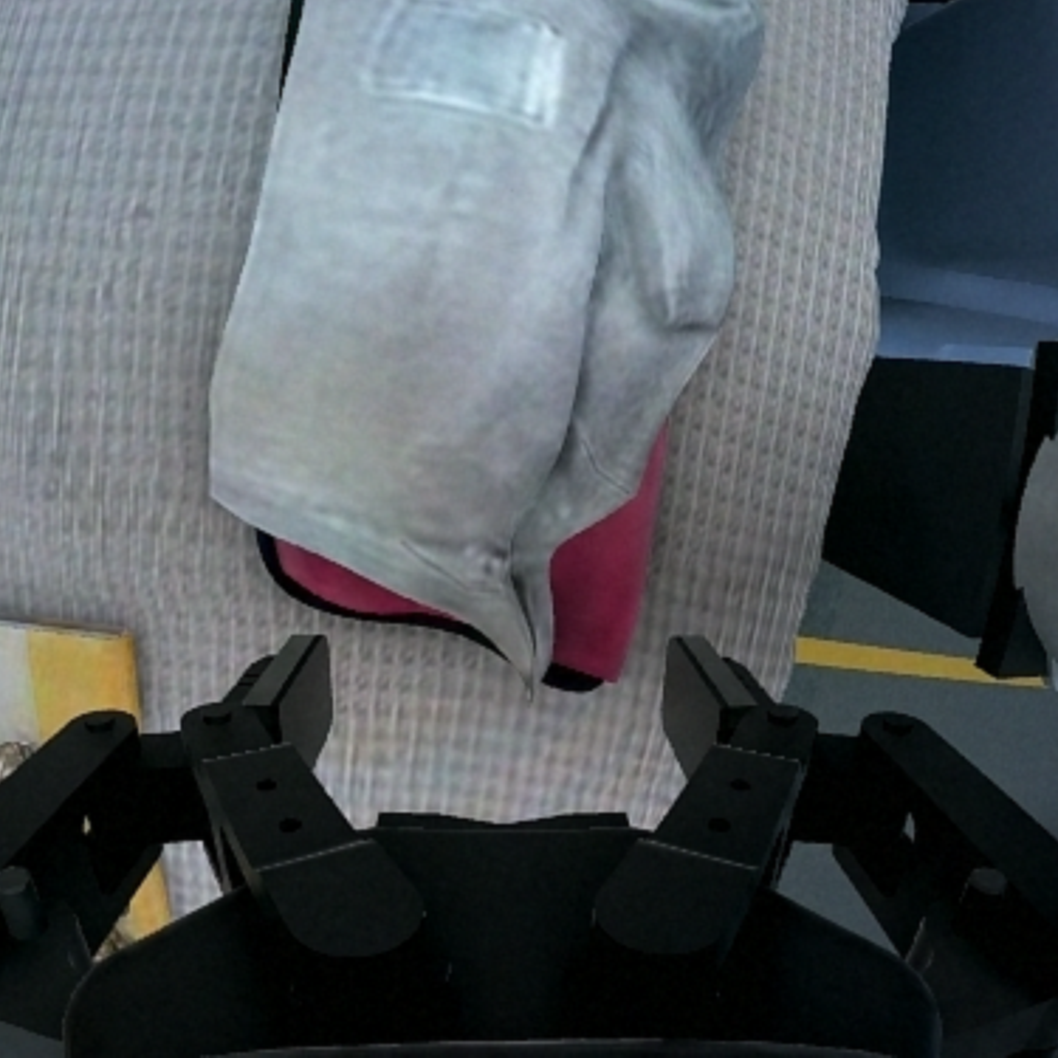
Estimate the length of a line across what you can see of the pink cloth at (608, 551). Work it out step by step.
Physical size ≈ 3.1 cm
Edge pixels: (561, 544), (648, 558)
Apparent size = √((648 - 561)² + (558 - 544)²) = 88 px
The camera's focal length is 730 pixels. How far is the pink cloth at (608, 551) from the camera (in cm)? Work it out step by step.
Depth = focal length × physical size / apparent size = 730 × 3.1 / 88 = 25.7 cm
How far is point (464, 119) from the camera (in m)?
0.175
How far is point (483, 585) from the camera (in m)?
0.213
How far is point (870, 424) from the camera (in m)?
0.413
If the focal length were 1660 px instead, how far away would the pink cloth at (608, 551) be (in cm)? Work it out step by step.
Depth = focal length × physical size / apparent size = 1660 × 3.1 / 88 = 58.5 cm
